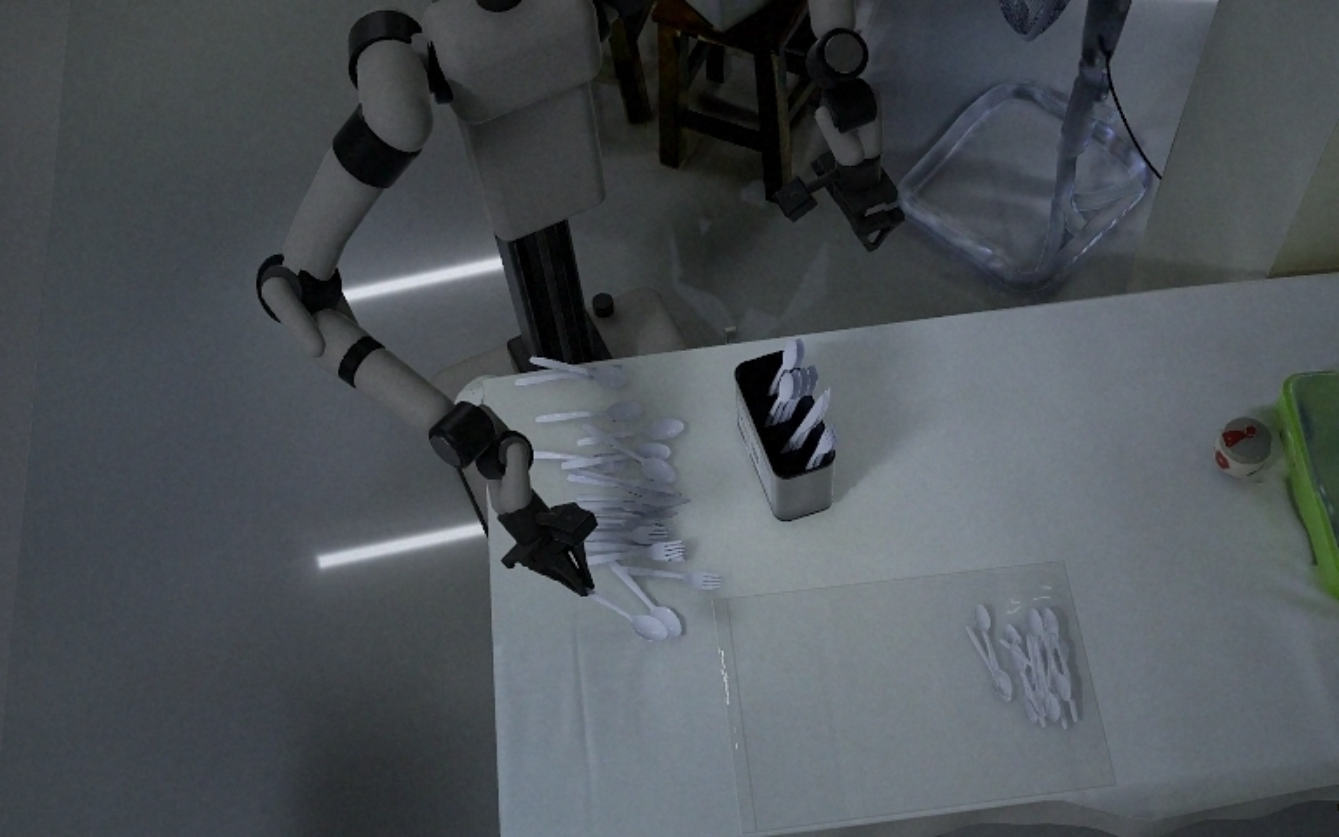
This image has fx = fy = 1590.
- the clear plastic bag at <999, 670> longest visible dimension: 0.5 meters
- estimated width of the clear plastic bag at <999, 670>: 0.3 meters
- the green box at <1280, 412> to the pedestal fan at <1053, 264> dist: 1.1 meters
